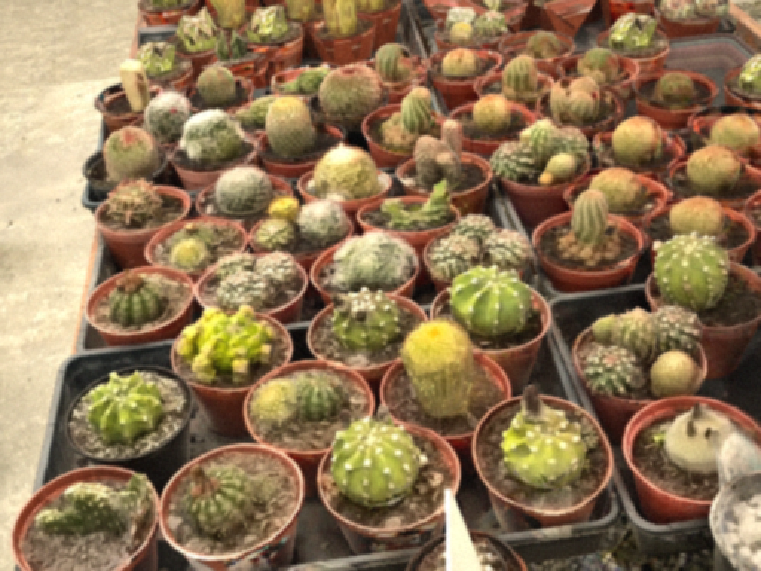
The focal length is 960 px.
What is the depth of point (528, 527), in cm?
67.4
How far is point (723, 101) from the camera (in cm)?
123.6
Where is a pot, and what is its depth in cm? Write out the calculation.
Position in the image: (116, 311)
Endpoints: (84, 311), (194, 298)
Span in the image = √((194 - 84)² + (311 - 298)²) = 111 px
Physical span ≈ 9.9 cm
Depth = focal length × physical span / span in the image = 960 × 9.9 / 111 = 85.6 cm
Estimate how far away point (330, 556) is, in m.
0.705
